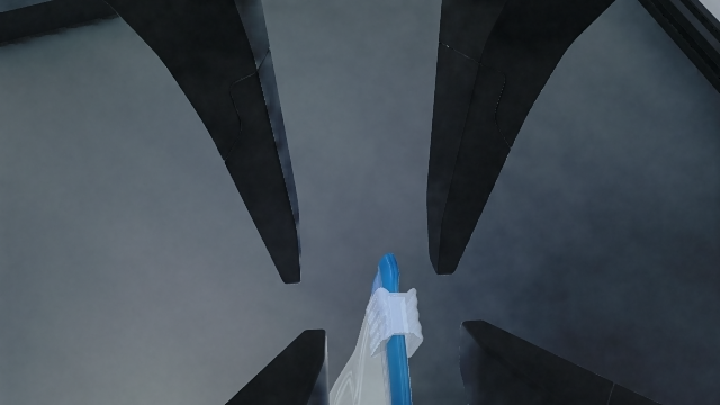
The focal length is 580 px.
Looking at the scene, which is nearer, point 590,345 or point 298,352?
point 298,352

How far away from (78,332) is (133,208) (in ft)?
0.243

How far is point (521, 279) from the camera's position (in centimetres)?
30.7

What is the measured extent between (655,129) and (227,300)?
0.278 m

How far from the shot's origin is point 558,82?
385mm

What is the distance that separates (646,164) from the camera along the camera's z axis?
0.348m

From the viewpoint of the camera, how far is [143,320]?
29.4 cm

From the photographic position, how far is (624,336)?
0.951 ft

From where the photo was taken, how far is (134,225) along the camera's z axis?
0.324 metres

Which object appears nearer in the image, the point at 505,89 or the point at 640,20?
the point at 505,89

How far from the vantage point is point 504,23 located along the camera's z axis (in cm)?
10.1

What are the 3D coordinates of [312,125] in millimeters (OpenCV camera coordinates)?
(-30, -48, 364)

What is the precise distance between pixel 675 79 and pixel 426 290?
0.765 ft

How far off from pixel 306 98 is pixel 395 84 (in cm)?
5.9

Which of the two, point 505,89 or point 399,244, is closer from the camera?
point 505,89

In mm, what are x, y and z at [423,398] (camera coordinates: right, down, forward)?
(30, 92, 273)

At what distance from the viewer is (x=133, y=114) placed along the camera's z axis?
1.208 feet
